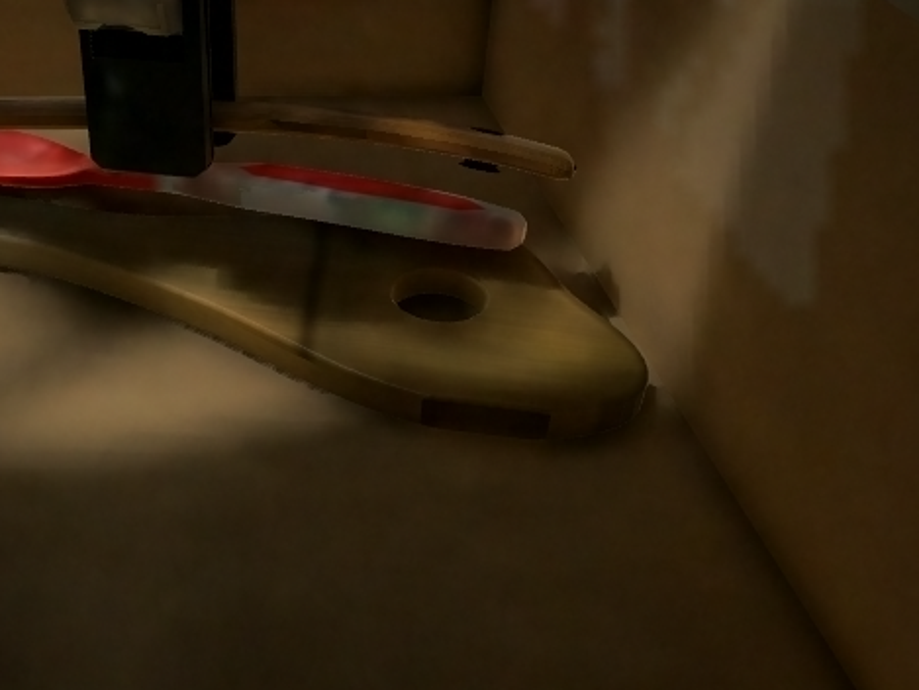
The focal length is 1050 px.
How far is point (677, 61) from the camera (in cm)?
20.3
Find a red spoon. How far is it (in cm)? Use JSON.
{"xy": [20, 147], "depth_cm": 25.9}
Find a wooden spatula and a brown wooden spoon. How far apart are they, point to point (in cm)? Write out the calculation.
Wooden spatula: at (308, 283), depth ≈ 21.6 cm
Brown wooden spoon: at (424, 138), depth ≈ 20.3 cm
Difference across the image ≈ 3.7 cm
Depth difference = 21.6 - 20.3 = 1.3 cm
Total distance = √(difference across the image² + depth difference²) = √(3.7² + 1.3²) = 3.9 cm
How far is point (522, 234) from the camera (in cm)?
23.1
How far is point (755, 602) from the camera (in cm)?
17.4
